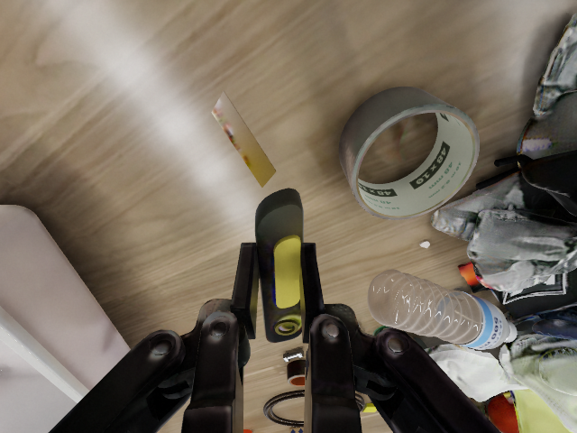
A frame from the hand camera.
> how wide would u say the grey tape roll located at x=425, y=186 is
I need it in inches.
about 3.7 inches
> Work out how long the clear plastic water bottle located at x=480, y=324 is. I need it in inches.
about 6.6 inches
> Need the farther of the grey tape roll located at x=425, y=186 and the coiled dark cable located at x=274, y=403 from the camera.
the coiled dark cable
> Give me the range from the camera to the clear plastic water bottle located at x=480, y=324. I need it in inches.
about 11.5 inches
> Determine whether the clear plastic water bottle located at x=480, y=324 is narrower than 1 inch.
no
